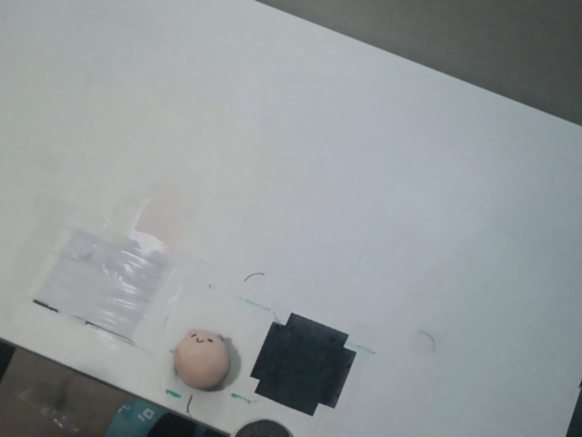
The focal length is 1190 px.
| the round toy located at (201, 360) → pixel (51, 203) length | 1.4 feet |
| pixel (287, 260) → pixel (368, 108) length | 1.1 feet |
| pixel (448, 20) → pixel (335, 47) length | 3.2 feet |
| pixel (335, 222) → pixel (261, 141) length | 0.7 feet |
